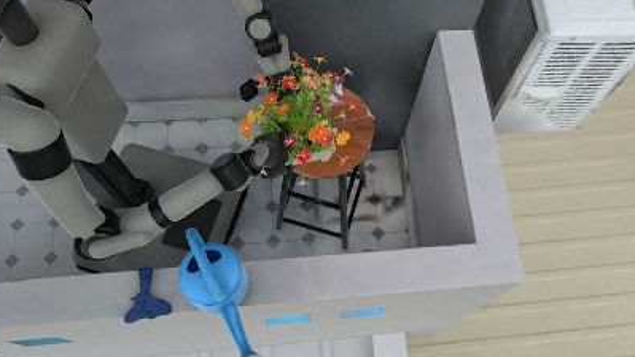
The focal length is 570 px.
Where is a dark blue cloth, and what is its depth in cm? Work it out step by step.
Pixel: (164, 308)
Edges: (138, 266), (149, 318)
Size in the image = √((149 − 138)² + (318 − 266)²) = 53 px
Actual size ≈ 12.1 cm
Distance from the camera = focal length × actual size ÷ size in the image = 570 × 12.1 ÷ 53 = 130.1 cm
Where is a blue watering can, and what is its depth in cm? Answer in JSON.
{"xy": [207, 278], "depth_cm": 112.5}
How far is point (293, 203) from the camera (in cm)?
225.4
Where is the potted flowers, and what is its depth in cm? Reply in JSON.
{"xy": [312, 133], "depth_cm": 131.4}
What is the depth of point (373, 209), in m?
2.266
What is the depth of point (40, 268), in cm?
208.5
